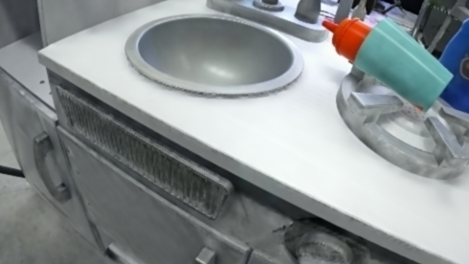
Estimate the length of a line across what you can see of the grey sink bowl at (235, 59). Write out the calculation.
True span ≈ 15.9 cm
Edge pixels: (125, 46), (304, 64)
Span in the image = √((304 − 125)² + (64 − 46)²) = 180 px
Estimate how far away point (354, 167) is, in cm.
18.7
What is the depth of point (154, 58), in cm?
29.9
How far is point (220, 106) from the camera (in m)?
0.211
